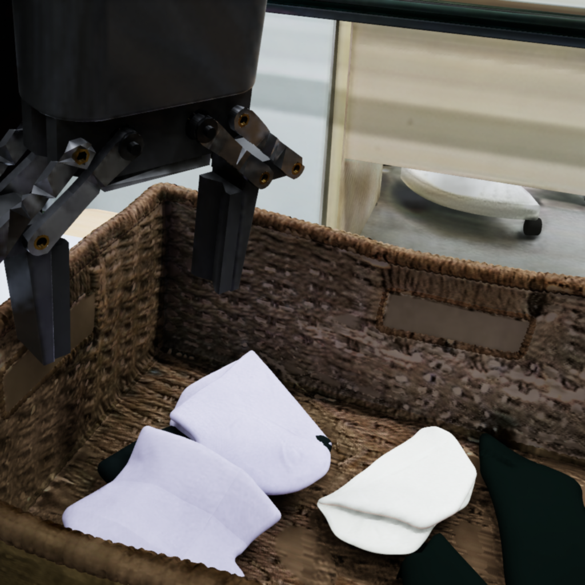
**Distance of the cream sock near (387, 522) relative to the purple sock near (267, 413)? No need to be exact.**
9 cm

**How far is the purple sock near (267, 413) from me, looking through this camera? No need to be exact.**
44 cm

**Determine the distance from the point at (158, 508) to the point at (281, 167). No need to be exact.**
17 cm

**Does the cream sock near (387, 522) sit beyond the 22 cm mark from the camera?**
yes

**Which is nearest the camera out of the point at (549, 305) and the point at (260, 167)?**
the point at (260, 167)

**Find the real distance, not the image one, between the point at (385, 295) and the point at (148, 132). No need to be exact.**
21 cm

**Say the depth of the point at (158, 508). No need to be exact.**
38 cm

